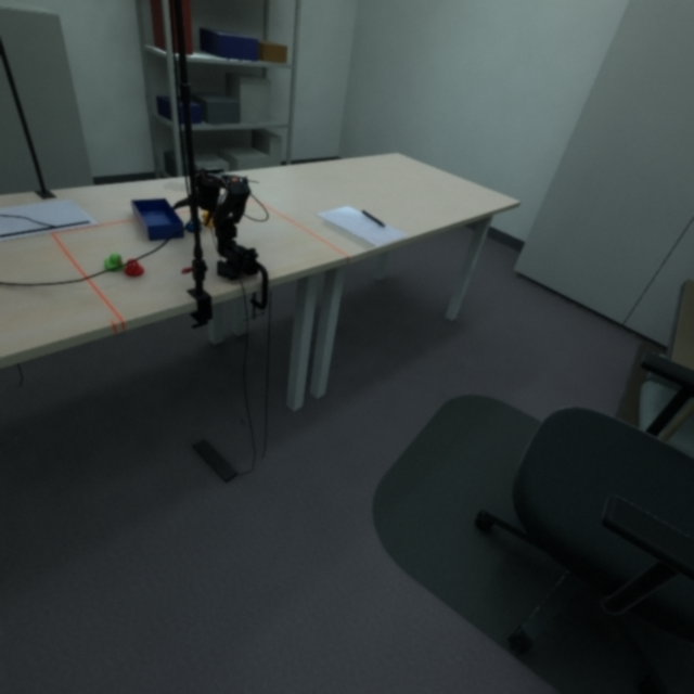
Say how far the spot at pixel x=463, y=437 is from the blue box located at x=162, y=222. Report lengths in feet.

roughly 4.6 feet

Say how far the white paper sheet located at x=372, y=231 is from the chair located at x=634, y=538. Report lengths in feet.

roughly 3.7 feet

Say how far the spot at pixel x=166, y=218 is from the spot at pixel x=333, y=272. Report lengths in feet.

roughly 1.8 feet

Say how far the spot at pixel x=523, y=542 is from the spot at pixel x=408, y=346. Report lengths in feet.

roughly 3.6 feet

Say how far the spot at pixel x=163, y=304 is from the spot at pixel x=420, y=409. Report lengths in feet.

roughly 4.1 feet

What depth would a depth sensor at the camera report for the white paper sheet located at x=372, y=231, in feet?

Roughly 5.0 feet from the viewpoint.

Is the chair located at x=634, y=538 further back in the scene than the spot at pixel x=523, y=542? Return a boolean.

false

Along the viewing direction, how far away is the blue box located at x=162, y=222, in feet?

4.3 feet from the camera.

